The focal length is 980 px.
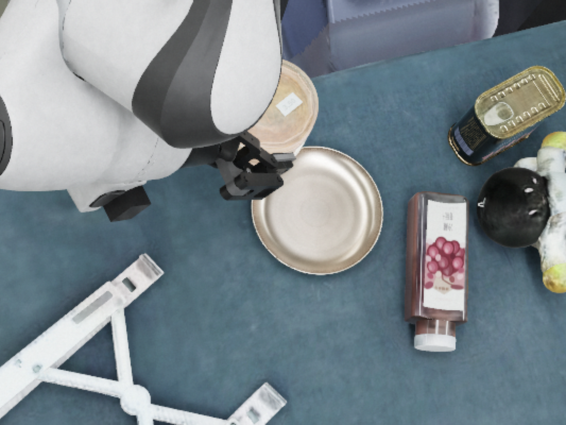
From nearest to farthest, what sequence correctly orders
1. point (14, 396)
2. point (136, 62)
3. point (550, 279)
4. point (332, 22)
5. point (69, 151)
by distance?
1. point (136, 62)
2. point (69, 151)
3. point (14, 396)
4. point (550, 279)
5. point (332, 22)

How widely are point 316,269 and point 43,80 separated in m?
0.477

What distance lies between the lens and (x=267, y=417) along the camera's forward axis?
95.8cm

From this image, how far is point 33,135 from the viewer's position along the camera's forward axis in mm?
578

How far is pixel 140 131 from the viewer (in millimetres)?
661

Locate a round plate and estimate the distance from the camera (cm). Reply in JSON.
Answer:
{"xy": [329, 227], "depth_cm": 102.5}

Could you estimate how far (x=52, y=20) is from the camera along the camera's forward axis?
1.892 feet

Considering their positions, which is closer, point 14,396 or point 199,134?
point 199,134

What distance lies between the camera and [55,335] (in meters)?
0.920

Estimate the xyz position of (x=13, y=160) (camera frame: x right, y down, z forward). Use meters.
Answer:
(-0.160, -0.031, 0.577)

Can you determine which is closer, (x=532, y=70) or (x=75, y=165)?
(x=75, y=165)

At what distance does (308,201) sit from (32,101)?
19.21 inches

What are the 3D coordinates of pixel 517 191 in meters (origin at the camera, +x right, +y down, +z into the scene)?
(0.238, -0.021, 0.993)

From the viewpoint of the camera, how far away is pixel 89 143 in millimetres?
616

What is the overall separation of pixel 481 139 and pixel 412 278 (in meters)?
0.161

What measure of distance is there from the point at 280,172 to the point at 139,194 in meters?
0.139

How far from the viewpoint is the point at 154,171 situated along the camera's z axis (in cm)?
70.0

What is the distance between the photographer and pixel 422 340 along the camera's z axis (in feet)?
3.203
